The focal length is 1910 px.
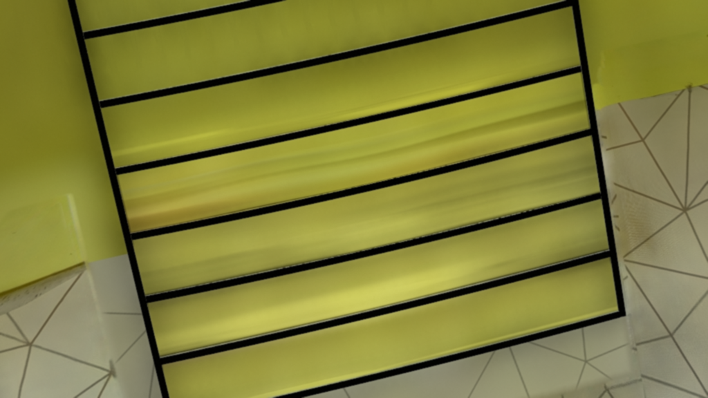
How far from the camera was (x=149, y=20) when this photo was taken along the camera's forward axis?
149.43 inches

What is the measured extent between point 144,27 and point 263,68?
10.10 inches

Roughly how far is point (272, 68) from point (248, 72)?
48 mm

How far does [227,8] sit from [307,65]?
20.3 cm

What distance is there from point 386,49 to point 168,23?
0.448 m

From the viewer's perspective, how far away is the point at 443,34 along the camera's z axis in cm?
390.6

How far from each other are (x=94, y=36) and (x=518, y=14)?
864 millimetres

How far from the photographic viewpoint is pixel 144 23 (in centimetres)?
379.6

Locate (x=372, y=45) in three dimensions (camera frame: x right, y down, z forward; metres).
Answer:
(0.037, -0.311, 3.888)

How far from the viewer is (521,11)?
12.855 ft

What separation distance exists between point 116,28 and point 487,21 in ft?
2.472

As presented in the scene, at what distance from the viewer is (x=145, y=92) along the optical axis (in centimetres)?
384.1

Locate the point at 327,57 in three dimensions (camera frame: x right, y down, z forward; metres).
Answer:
(-0.054, -0.288, 3.880)

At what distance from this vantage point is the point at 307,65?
387.8 centimetres

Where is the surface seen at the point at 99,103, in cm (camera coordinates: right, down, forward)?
(-50.9, -19.1, 383.2)

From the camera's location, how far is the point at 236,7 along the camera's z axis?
381.7 cm

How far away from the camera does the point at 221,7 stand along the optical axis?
3.811 metres

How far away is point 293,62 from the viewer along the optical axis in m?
3.875
